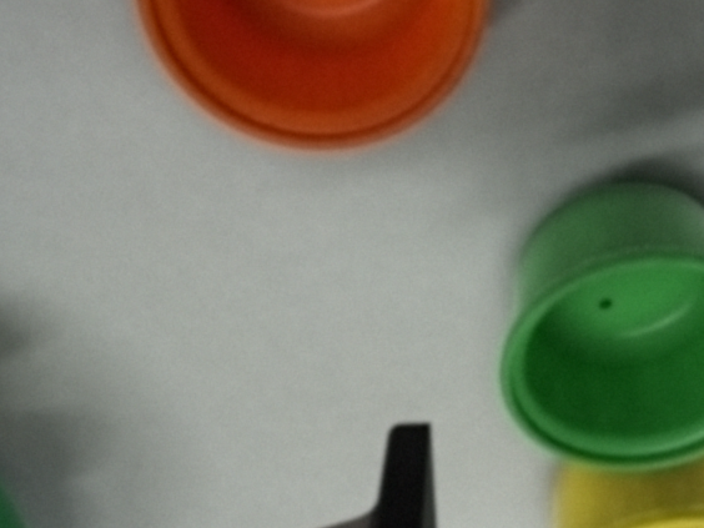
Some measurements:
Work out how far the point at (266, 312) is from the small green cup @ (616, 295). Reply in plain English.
distance from the point at (266, 312) to the small green cup @ (616, 295) is roughly 7.9 cm

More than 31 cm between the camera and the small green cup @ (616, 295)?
No.

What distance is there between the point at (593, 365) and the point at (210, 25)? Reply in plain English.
The estimated distance from the point at (210, 25) to the point at (593, 365) is 11.4 cm.

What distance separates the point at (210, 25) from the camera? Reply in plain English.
From the lens, the point at (210, 25) is about 18.2 cm away.

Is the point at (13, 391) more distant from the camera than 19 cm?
Yes.

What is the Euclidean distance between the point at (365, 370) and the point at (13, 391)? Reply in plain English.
The direct distance between the point at (365, 370) and the point at (13, 391) works out to 8.5 cm.

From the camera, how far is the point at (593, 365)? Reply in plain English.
The distance between the lens and the point at (593, 365) is 23.7 cm.

